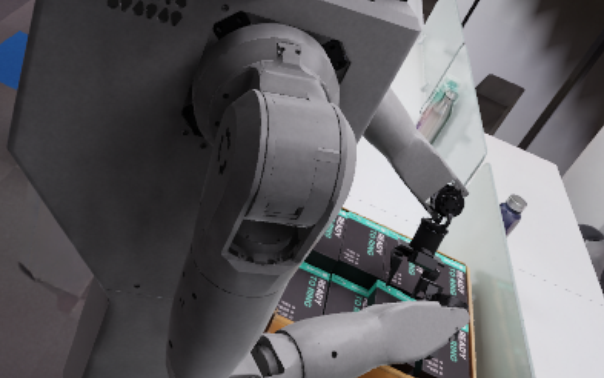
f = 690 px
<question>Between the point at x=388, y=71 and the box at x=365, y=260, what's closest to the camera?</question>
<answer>The point at x=388, y=71 is nearer.</answer>
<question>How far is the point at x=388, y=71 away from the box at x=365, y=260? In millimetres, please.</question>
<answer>approx 869 mm</answer>
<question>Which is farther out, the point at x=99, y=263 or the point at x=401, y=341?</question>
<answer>The point at x=401, y=341, I'd say.</answer>
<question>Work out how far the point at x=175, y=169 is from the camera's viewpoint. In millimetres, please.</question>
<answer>Around 789 mm.</answer>
